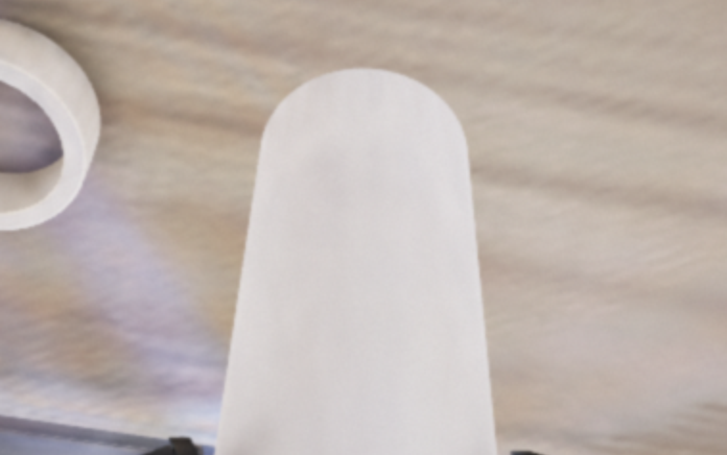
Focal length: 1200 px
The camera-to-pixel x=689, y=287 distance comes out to 28.0 cm.
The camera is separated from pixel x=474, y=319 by 13.5 cm.
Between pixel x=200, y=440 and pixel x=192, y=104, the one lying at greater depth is pixel x=200, y=440.
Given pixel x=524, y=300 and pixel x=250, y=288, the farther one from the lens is pixel x=524, y=300.
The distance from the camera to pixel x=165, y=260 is 27.9 cm.
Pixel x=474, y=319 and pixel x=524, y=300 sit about 15.1 cm from each other.
